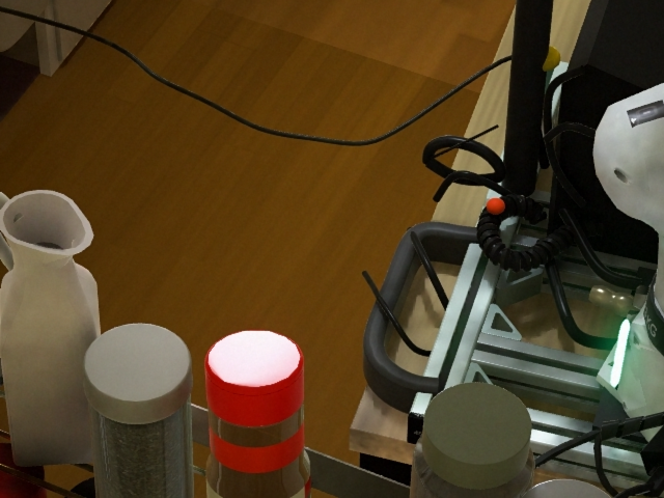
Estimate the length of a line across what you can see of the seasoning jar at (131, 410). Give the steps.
Physical span ~ 4.2 cm
Opposite edges: (88, 411), (190, 410)
Span in pixels = sqrt((190 - 88)**2 + (411 - 410)**2) = 102 px
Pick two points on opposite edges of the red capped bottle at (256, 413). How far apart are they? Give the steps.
Physical span ~ 3.8 cm
Opposite edges: (208, 414), (303, 413)
Span in pixels = sqrt((303 - 208)**2 + (414 - 413)**2) = 95 px
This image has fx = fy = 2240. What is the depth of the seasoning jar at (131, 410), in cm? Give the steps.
Distance from the camera = focal length * physical span / span in pixels = 2240 * 4.2 / 102 = 92.2 cm
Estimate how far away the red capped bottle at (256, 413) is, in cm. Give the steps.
Distance from the camera = focal length * physical span / span in pixels = 2240 * 3.8 / 95 = 89.6 cm
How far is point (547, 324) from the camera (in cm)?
213.5
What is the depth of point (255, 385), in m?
0.87
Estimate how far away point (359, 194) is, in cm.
348.0
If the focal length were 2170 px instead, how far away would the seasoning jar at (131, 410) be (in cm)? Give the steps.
Distance from the camera = focal length * physical span / span in pixels = 2170 * 4.2 / 102 = 89.4 cm
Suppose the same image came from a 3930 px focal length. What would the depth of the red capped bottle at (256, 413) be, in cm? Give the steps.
Distance from the camera = focal length * physical span / span in pixels = 3930 * 3.8 / 95 = 157.2 cm
